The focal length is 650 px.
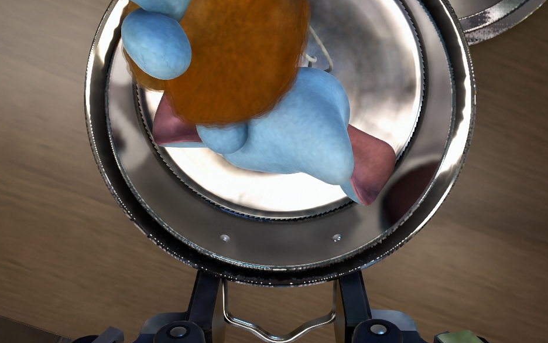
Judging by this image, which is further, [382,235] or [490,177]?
[490,177]

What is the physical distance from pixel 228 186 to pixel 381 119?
5.2cm

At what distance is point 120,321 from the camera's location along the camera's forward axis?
26.9 centimetres

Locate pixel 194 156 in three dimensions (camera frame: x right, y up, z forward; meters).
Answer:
(-0.025, 0.005, 0.203)

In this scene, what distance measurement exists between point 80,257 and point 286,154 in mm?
134

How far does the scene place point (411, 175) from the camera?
0.617 feet

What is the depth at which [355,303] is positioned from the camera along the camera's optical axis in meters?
0.174

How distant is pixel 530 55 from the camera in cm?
22.6

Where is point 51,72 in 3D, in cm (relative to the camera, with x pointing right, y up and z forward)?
(-7.8, 3.5, 23.0)

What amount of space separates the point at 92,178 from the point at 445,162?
0.135 meters

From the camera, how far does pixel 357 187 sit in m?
0.191

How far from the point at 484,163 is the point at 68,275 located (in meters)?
0.167

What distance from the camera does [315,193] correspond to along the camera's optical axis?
207 millimetres

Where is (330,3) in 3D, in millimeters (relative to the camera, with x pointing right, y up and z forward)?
(16, 48, 185)

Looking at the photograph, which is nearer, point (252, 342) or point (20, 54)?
point (20, 54)

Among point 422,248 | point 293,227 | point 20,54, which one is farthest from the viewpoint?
point 422,248

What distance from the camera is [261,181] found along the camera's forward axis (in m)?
0.205

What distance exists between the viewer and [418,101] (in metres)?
0.195

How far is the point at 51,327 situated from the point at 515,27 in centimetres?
21.3

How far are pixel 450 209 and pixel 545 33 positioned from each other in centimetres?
7.2

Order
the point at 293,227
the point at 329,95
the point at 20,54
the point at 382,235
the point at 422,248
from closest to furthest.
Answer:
1. the point at 329,95
2. the point at 382,235
3. the point at 293,227
4. the point at 20,54
5. the point at 422,248

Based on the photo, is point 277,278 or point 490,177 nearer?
point 277,278

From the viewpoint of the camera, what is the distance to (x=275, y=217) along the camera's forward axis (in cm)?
20.9
